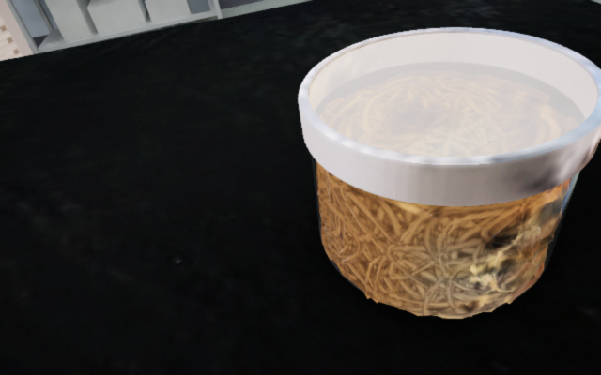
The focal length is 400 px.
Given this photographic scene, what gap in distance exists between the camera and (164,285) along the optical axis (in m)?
0.153

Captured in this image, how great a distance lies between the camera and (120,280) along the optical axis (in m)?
0.158

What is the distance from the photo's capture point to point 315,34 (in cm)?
34.0

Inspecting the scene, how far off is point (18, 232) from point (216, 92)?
0.476ft

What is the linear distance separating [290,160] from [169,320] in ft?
0.316

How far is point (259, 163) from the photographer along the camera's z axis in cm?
20.6

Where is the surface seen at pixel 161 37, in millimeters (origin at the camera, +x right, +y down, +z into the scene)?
(-134, -146, 391)

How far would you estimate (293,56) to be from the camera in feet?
1.013

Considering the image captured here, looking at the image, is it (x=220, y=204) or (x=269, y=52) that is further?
(x=269, y=52)

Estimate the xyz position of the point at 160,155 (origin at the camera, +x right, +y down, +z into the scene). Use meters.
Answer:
(-0.078, -0.018, 0.225)

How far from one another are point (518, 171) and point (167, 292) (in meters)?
0.123

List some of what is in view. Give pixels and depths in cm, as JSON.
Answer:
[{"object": "round container", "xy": [430, 142], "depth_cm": 9.7}]

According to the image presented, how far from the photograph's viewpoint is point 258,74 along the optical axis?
0.292 metres

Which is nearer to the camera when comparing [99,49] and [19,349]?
[19,349]

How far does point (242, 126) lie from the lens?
0.238m

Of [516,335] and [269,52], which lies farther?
[269,52]

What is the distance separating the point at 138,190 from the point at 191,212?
38 millimetres

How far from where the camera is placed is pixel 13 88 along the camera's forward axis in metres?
0.338
